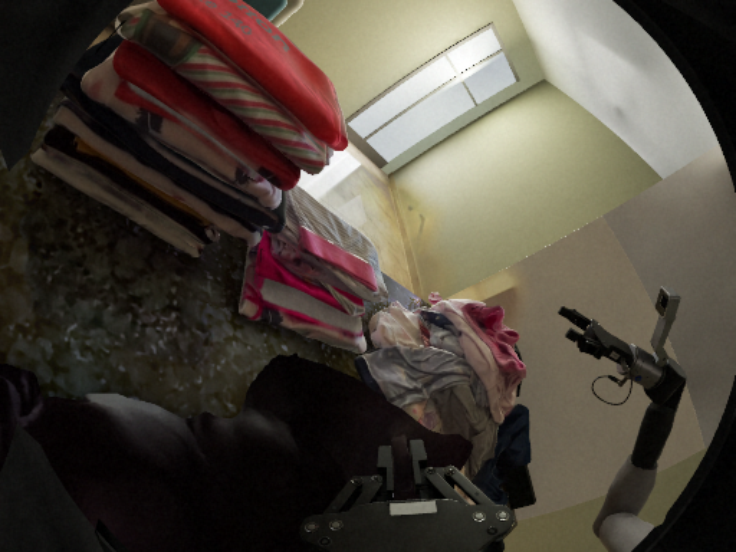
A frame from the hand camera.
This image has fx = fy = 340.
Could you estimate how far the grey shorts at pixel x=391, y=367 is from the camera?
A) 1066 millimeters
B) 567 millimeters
B
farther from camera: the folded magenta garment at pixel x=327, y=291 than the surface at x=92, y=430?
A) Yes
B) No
A
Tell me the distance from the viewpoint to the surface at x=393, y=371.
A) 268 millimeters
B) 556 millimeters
B
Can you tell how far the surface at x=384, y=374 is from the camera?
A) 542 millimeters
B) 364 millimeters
A
